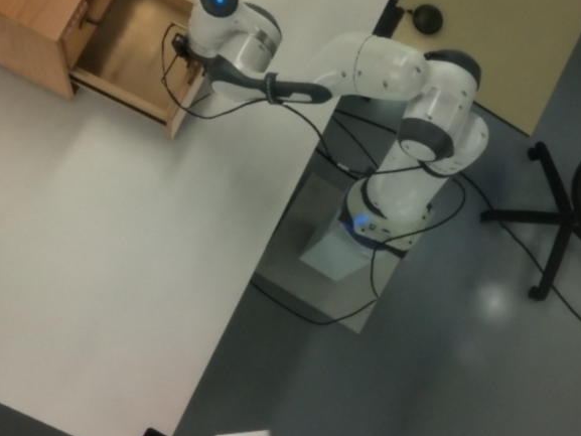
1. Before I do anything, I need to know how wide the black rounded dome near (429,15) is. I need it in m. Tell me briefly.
0.08 m, roughly.
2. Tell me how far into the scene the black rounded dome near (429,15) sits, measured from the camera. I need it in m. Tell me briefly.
Roughly 2.14 m.
